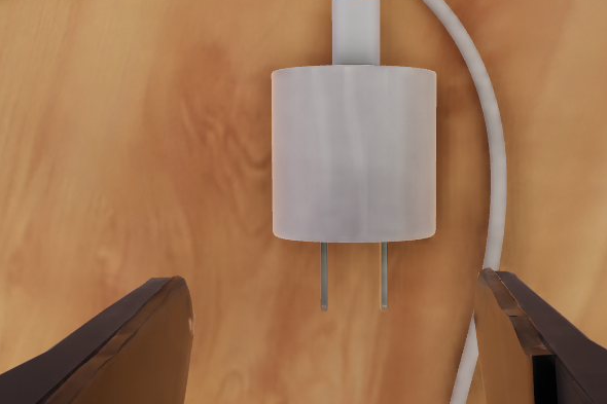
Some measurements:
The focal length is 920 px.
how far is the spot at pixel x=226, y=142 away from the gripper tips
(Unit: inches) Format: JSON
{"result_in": 4}
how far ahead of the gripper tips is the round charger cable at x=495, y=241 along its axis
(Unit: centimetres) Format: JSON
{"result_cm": 4}
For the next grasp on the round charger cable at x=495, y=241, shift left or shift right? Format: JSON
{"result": "right"}
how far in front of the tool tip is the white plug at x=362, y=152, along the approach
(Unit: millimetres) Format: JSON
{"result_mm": 38}
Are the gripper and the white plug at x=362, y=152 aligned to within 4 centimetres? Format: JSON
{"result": true}
